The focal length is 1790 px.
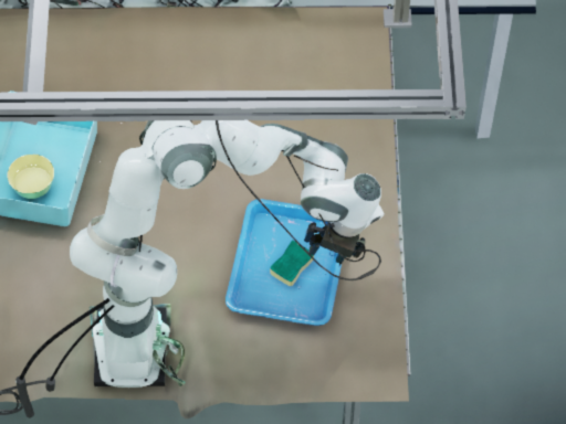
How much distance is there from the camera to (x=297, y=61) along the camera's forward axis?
4.828 metres

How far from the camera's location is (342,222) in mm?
4181

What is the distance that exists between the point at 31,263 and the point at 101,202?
24.4 centimetres

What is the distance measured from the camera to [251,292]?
4.457m

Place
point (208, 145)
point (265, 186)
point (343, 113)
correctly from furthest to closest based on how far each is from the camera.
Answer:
1. point (265, 186)
2. point (208, 145)
3. point (343, 113)

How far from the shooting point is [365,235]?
179.00 inches

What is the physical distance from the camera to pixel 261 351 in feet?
14.351

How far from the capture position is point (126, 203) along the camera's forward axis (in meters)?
3.940

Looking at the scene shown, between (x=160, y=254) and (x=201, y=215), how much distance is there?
1.724 feet

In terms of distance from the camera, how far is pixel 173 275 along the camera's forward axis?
405.6 cm

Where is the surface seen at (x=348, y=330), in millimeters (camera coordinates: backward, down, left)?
(-4406, 293, -162)

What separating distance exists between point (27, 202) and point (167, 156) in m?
0.725

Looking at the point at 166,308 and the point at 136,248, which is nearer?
the point at 136,248

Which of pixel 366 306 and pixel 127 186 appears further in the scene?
pixel 366 306

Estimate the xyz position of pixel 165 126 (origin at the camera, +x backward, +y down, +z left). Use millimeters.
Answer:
(-3922, -188, 258)

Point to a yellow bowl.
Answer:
(23,172)

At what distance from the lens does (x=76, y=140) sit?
468.6 centimetres

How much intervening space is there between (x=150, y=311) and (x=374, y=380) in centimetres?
56.7
